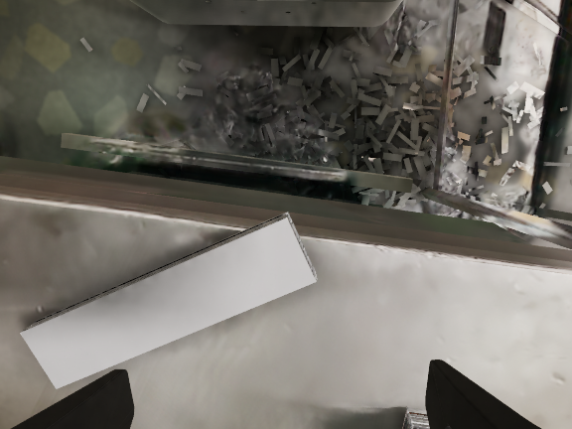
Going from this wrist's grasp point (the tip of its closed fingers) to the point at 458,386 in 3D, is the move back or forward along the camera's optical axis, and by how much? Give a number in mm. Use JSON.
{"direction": "back", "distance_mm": 23}

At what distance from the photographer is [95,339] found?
225 millimetres

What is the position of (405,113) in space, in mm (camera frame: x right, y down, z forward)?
(269, -226, 932)

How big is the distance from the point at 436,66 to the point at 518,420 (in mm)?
938

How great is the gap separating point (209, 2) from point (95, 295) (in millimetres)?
610

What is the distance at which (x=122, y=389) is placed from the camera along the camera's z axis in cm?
10.3

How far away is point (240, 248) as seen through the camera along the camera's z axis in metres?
0.21

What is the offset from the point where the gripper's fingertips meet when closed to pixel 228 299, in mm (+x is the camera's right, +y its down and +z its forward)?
(-27, 1, 110)

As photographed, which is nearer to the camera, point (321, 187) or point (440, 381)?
point (440, 381)

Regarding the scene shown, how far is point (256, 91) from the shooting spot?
3.029 ft

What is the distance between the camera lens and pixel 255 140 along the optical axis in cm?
96.5

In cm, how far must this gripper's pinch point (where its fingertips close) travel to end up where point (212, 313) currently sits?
11.9

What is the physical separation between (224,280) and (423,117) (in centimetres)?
82.0

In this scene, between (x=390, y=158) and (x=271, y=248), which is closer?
(x=271, y=248)

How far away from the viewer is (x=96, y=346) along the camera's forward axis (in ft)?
0.74

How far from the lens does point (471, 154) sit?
0.94 meters

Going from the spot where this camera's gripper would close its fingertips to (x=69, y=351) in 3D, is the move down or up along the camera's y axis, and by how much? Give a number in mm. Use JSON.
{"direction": "down", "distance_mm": 29}

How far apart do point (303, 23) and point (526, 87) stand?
50.1cm

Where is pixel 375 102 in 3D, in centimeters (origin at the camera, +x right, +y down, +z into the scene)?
(19.7, -24.4, 90.9)

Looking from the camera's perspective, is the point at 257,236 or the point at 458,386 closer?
the point at 458,386

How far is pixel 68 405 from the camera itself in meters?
0.08

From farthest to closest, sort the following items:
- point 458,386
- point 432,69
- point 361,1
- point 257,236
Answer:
point 432,69
point 361,1
point 257,236
point 458,386

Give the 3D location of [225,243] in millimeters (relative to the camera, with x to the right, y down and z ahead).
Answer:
(-29, 14, 210)

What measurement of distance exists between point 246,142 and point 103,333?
2.555ft

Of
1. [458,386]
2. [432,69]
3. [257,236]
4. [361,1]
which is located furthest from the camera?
[432,69]

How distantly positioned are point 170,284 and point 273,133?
2.517ft

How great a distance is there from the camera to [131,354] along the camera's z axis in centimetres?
22.6
